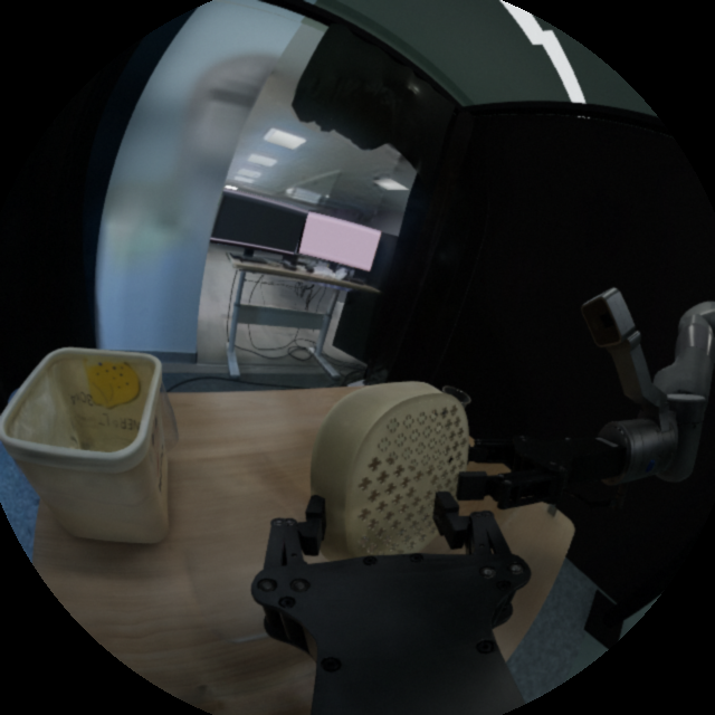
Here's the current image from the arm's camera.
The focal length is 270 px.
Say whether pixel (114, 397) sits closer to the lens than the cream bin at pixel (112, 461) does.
no
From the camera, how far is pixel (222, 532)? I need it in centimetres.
About 22.4 centimetres.
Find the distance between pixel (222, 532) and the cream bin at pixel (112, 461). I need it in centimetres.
~16.6 centimetres
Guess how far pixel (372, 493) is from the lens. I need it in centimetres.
About 12.4 centimetres.
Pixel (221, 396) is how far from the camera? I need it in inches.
About 17.5 inches from the camera.
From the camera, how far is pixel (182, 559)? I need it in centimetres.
About 17.3 centimetres.
